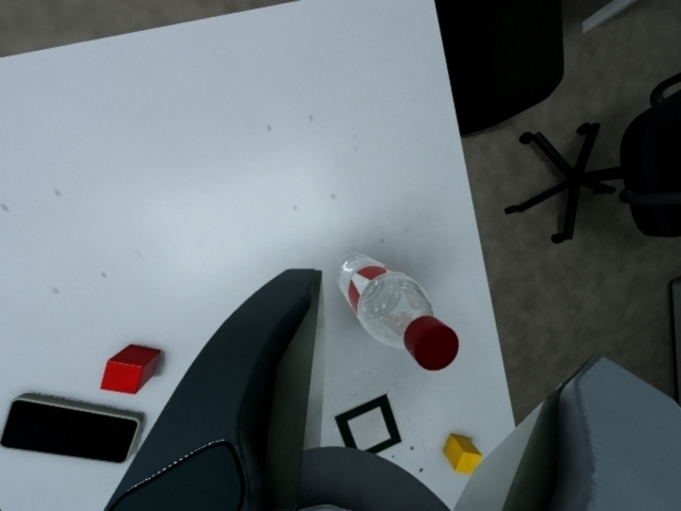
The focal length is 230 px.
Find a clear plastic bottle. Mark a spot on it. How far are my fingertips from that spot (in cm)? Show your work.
Where the fingertips would meet: pixel (350, 314), depth ≈ 12.5 cm
Clear plastic bottle: pixel (370, 282), depth ≈ 20.4 cm
Forward = object depth - fingertip depth = 20.4 - 12.5 = 7.9 cm
Right of the fingertips ≈ 2.2 cm
Down from the fingertips ≈ -0.7 cm
Total distance = sqrt(forward^2 + right^2 + down^2) = sqrt(7.9^2 + 2.2^2 + (-0.7)^2) = 8.2 cm
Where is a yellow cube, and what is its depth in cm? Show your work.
Location: (462, 448)
Edges: (449, 463), (473, 444)
Size in the image = sqrt((473 - 449)^2 + (463 - 444)^2) = 31 px
Real size ≈ 5.6 cm
Distance = focal length * real size / size in the image = 230 * 5.6 / 31 = 41.5 cm
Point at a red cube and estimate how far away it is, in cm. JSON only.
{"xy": [138, 368], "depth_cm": 28.7}
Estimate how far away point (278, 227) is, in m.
0.331
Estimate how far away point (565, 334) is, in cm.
144.7
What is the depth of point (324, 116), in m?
0.321
